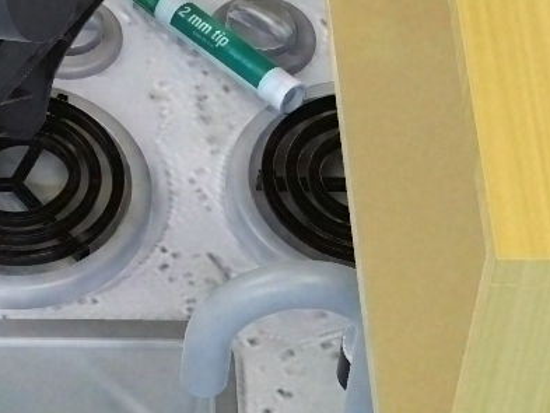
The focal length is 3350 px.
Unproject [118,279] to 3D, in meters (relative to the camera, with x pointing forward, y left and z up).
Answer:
(1.538, 0.072, -0.033)

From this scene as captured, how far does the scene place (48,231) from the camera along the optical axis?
152.9 centimetres

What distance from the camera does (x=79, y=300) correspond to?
152.8 centimetres

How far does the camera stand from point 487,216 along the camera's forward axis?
3.251 feet

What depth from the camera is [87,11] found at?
57.06 inches

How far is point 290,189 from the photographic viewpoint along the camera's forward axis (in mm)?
1560

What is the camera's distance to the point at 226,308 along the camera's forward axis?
1304 millimetres

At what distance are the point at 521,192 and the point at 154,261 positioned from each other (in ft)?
1.864

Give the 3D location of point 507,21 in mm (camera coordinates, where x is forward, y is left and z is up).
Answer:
(1040, -72, 57)

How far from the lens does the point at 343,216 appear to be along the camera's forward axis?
155.4 centimetres

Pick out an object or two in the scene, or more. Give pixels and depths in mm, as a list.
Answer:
- tap spout (213, 336): 1312 mm

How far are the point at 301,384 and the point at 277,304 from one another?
0.700ft

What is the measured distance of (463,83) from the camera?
3.380ft

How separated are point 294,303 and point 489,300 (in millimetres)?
314
